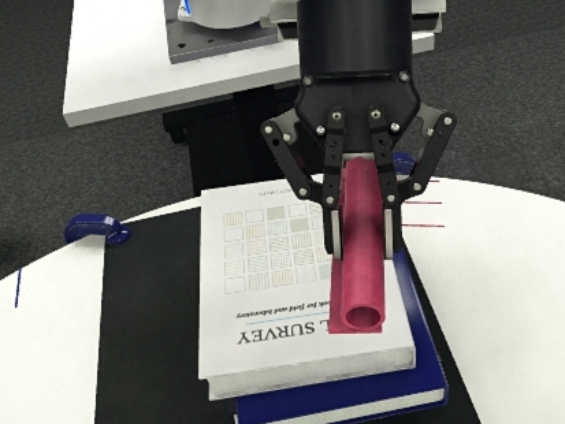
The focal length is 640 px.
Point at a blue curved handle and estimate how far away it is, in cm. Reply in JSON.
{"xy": [74, 230], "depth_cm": 82.5}
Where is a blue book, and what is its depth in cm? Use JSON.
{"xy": [356, 405], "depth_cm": 54.8}
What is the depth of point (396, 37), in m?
0.397
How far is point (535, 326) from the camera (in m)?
0.680
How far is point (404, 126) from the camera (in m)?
0.428
